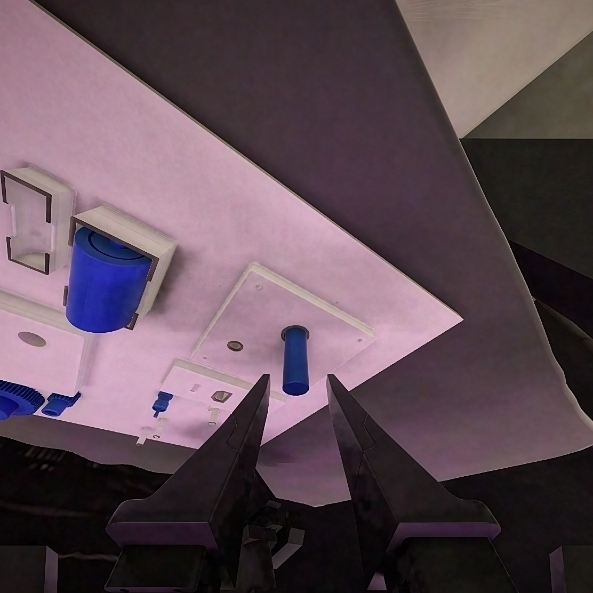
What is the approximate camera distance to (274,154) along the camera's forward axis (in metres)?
0.10

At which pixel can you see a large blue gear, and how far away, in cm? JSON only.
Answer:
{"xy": [5, 400], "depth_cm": 21.4}

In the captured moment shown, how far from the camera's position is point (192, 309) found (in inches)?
6.09

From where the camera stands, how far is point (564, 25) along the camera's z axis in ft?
1.23

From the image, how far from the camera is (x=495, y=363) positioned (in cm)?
21.5

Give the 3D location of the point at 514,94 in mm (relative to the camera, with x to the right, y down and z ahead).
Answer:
(514, -485, 448)

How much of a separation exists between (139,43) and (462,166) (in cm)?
15.8

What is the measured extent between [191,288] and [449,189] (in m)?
0.17

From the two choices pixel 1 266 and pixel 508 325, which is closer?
pixel 1 266

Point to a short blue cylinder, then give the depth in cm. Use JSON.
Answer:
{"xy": [299, 380], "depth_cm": 12.5}

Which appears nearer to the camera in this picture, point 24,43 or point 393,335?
point 24,43

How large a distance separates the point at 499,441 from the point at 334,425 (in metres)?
0.40

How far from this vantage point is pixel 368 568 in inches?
3.40

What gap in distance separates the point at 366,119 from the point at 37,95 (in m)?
0.14

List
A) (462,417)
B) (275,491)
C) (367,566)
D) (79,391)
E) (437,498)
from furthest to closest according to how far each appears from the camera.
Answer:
(275,491) > (462,417) > (79,391) > (367,566) > (437,498)

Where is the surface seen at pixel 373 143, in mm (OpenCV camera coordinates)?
(39, -78, 97)

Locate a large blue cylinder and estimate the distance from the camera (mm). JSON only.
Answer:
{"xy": [101, 259], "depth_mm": 91}

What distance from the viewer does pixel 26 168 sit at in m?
0.09

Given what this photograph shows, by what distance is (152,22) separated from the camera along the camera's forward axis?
6.9 centimetres

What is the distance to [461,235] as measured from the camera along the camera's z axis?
0.13 m
